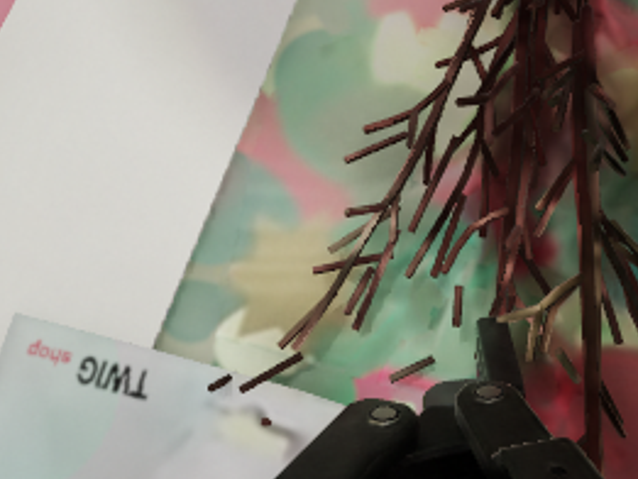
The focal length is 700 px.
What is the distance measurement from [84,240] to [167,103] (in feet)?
0.14

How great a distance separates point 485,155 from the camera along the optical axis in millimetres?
187

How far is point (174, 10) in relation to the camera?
212mm

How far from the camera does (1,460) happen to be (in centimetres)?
19.4

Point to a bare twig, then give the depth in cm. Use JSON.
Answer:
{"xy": [587, 201], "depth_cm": 16.1}

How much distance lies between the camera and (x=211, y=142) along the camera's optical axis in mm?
203

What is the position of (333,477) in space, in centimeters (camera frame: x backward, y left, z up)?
(-9.8, -0.3, -3.4)

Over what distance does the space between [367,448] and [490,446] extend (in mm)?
19

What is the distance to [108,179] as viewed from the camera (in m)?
0.21

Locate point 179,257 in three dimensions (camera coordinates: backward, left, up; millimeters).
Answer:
(-198, 36, -6)

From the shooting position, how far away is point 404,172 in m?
0.18

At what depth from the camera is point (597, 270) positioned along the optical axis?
158mm

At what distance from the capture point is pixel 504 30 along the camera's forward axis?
189 mm

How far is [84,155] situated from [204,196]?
0.04m
